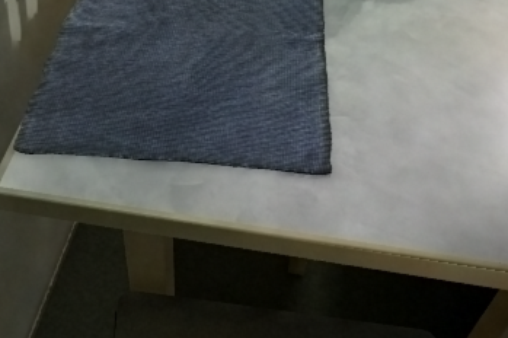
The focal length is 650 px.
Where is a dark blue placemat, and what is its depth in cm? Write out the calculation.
Pixel: (160, 24)
Edges: (56, 42), (325, 61)
Span in pixels = √((325 - 56)² + (61 - 42)²) = 270 px
Real span ≈ 32.9 cm
Depth = focal length · real span / span in pixels = 650 · 32.9 / 270 = 79.2 cm
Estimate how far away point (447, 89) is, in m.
0.737
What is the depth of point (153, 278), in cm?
91.3
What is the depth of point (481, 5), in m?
0.847
